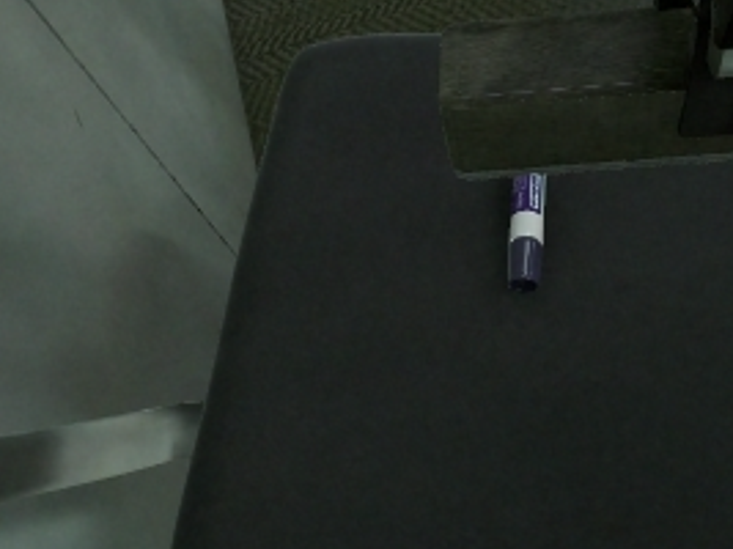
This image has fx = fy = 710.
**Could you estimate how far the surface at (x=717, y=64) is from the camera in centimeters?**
17.1 centimeters

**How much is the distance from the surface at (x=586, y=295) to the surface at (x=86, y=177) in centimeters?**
50.9 centimeters

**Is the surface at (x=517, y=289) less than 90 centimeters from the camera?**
yes

